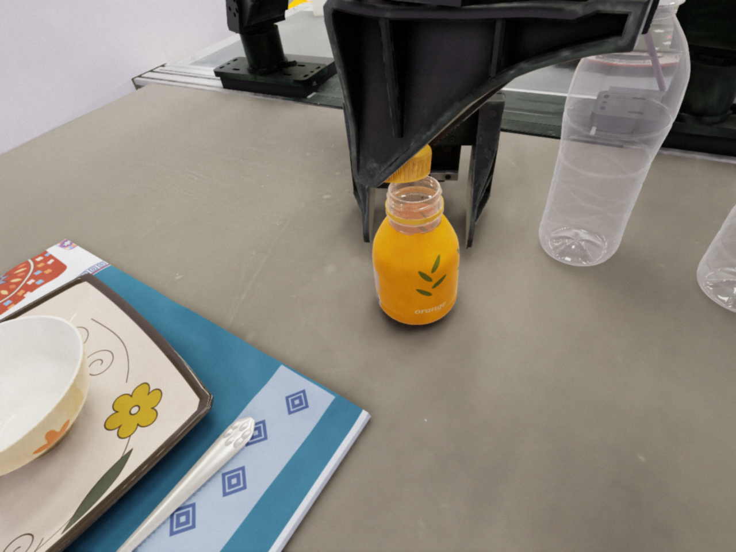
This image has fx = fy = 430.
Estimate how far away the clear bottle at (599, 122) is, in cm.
27.8
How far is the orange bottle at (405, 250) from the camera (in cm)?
30.6
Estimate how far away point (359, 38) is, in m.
0.168
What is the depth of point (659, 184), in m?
0.436
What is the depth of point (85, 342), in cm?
34.1
